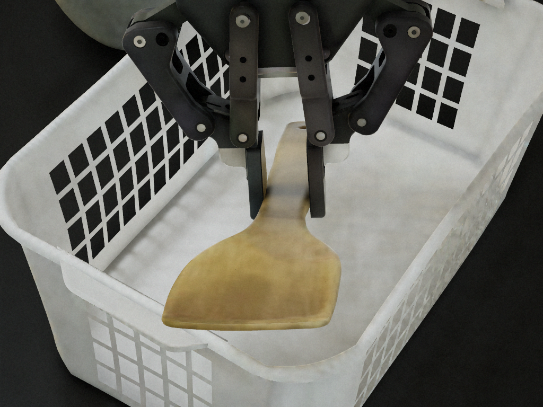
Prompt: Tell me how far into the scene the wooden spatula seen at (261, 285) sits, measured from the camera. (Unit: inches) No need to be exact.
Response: 19 inches

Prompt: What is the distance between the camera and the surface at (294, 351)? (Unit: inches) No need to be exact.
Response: 27 inches

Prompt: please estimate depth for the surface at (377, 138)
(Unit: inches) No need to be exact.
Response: 31 inches

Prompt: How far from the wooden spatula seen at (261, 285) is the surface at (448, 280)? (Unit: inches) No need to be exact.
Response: 10 inches

